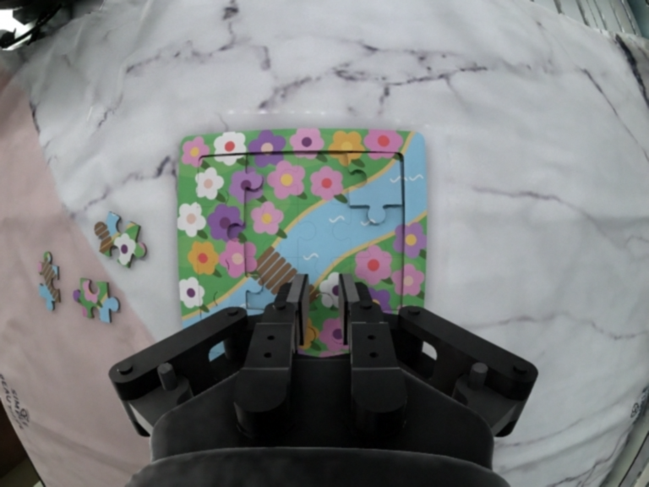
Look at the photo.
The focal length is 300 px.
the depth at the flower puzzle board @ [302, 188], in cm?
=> That's 16.9 cm.
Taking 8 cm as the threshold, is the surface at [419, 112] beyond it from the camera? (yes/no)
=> Yes.
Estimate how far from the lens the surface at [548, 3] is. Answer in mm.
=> It's 162 mm away.
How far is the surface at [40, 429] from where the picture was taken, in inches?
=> 7.3 in, roughly.
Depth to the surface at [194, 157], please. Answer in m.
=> It's 0.166 m away.
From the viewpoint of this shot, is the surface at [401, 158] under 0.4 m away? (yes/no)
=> Yes.
